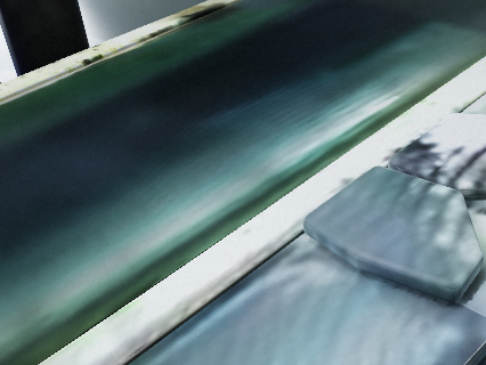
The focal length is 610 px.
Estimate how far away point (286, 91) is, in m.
0.705
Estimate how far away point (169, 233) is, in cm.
50.9
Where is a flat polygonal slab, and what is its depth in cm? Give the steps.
Location: (378, 205)
Endpoints: (327, 200), (483, 257)
Size in the image = √((483 - 327)² + (257 - 200)²) = 166 px
True size ≈ 12.2 cm
Depth = focal length × true size / size in the image = 610 × 12.2 / 166 = 44.8 cm
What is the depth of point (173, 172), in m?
0.588
